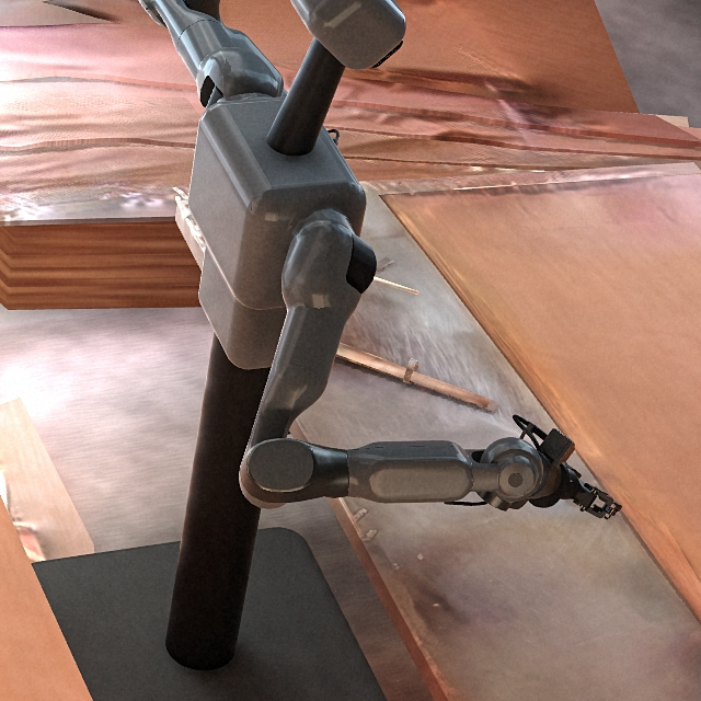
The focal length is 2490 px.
Is the point at (383, 165) more than 10 m from where the picture was taken? -> no
Camera distance of the point at (125, 510)? No need to be exact. Tell me briefly. -> About 5.2 m.
Which of the two, the point at (353, 267) or the point at (404, 285), is further from the camera? Tell me briefly. -> The point at (404, 285) is further away.
The point at (297, 634) — depth? No need to be exact. Tell me briefly. -> About 4.6 m from the camera.
Estimate the camera's range to the point at (674, 553). No need to be exact. Tell me briefly. -> About 4.2 m.
So how far is the point at (462, 611) from the point at (353, 267)? No need to be exact. Tell me briefly. -> Looks like 0.6 m.
